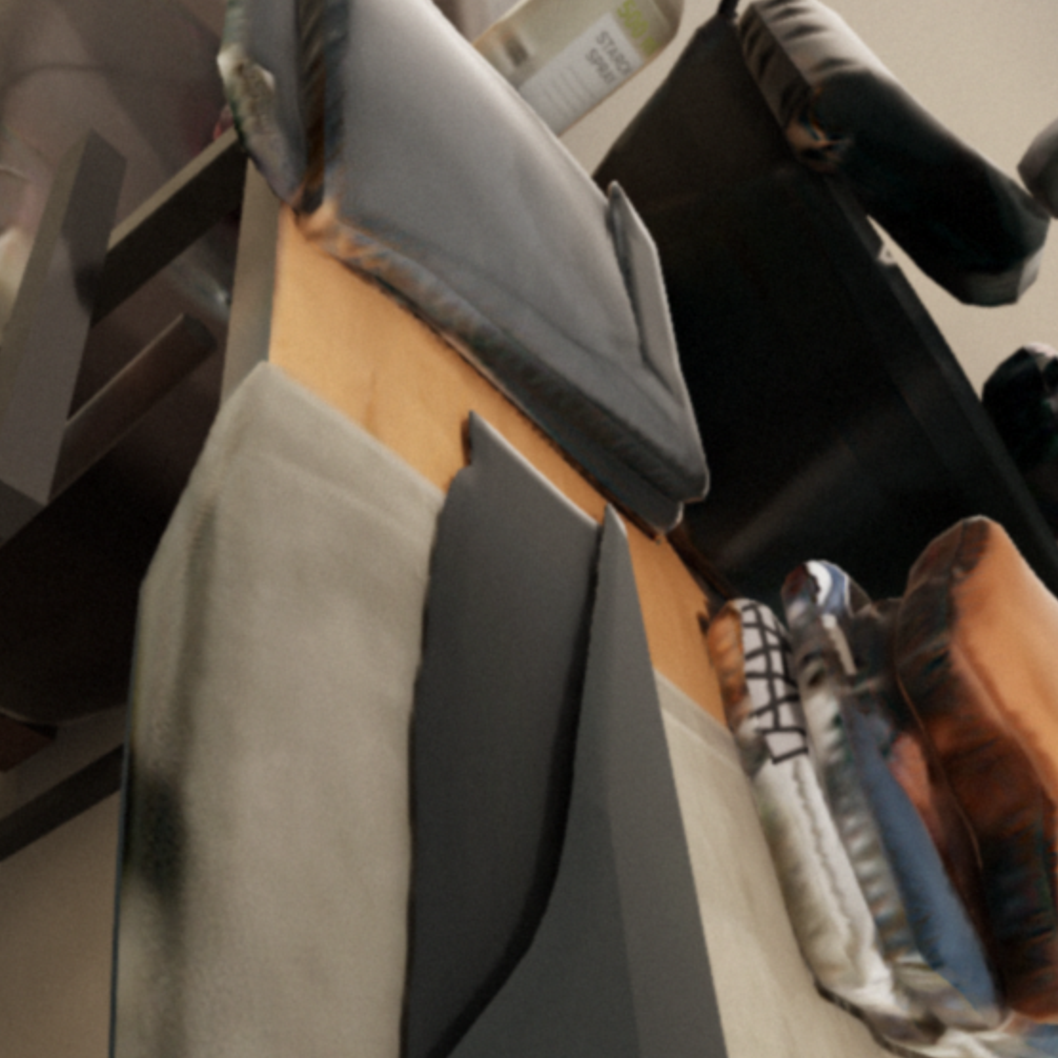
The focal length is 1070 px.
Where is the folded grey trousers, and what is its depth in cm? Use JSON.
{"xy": [408, 195], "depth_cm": 33.2}
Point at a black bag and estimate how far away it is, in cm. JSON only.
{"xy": [997, 250], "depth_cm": 47.0}
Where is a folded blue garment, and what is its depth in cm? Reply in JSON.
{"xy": [921, 931], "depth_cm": 35.2}
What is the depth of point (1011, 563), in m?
0.408
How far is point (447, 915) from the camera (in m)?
0.211
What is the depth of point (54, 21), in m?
1.162
